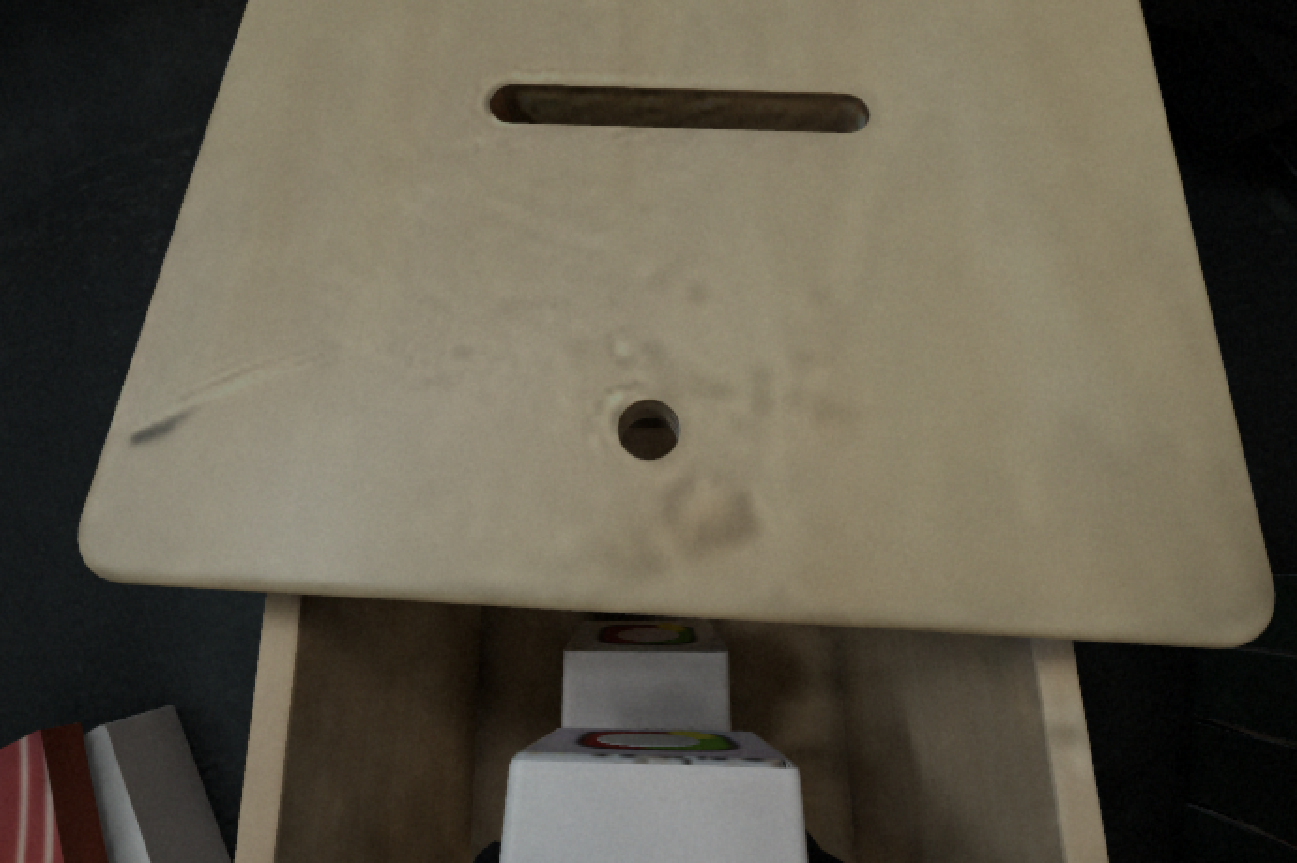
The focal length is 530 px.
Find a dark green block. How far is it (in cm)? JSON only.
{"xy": [1296, 811], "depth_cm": 12.7}
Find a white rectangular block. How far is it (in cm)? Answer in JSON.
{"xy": [635, 826], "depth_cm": 6.4}
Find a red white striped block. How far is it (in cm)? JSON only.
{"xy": [15, 837], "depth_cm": 12.5}
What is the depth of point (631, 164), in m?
0.081
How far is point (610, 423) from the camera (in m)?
0.070
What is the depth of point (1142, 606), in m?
0.063
